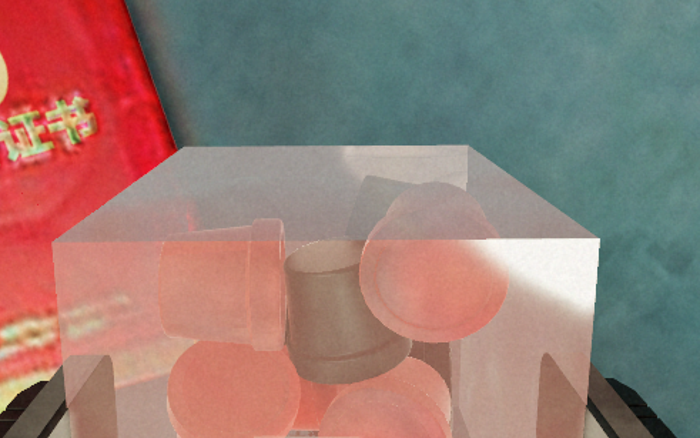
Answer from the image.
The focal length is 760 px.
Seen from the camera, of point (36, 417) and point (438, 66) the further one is point (438, 66).
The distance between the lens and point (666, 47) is 36cm.
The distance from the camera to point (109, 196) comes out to 35cm.
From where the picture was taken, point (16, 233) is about 36cm away.
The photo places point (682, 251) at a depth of 39cm.
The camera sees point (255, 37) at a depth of 35cm.
